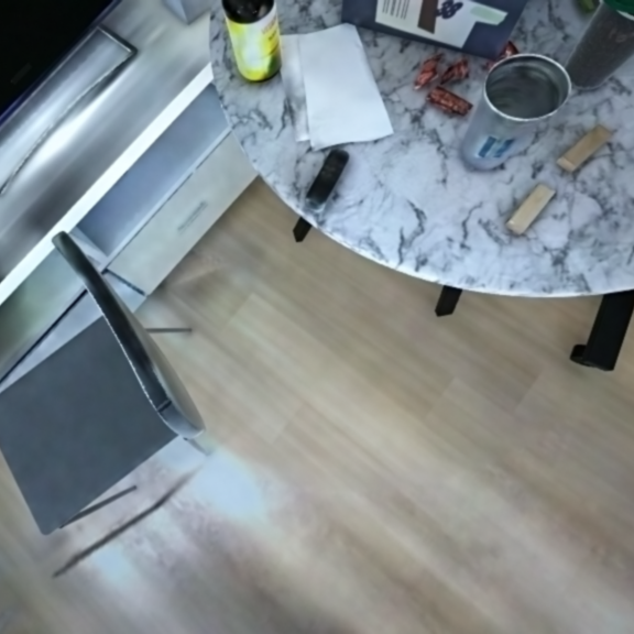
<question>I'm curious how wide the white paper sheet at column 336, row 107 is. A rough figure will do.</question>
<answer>Approximately 5 inches.</answer>
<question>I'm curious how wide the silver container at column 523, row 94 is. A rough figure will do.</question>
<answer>Approximately 4 inches.</answer>
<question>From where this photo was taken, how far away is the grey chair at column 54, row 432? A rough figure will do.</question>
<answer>Approximately 34 inches.</answer>
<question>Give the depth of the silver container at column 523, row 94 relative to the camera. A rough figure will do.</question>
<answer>Approximately 20 inches.</answer>
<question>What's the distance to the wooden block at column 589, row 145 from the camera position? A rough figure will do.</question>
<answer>Approximately 21 inches.</answer>
